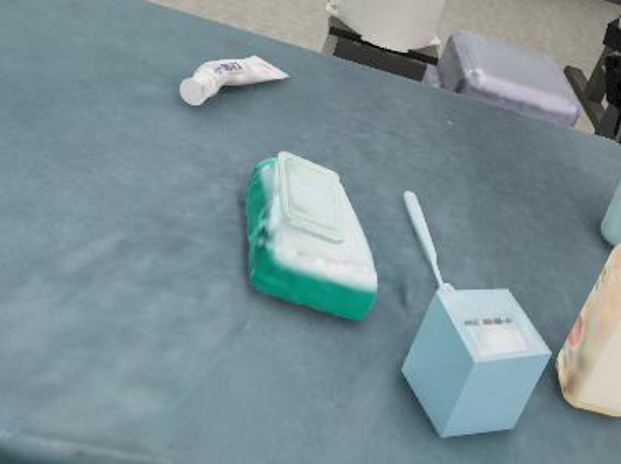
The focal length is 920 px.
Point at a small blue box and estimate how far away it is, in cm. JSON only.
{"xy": [473, 351], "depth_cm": 67.5}
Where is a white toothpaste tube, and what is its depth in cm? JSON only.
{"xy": [254, 68], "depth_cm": 110.8}
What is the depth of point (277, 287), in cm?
76.8
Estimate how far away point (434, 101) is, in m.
1.262
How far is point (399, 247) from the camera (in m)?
0.914
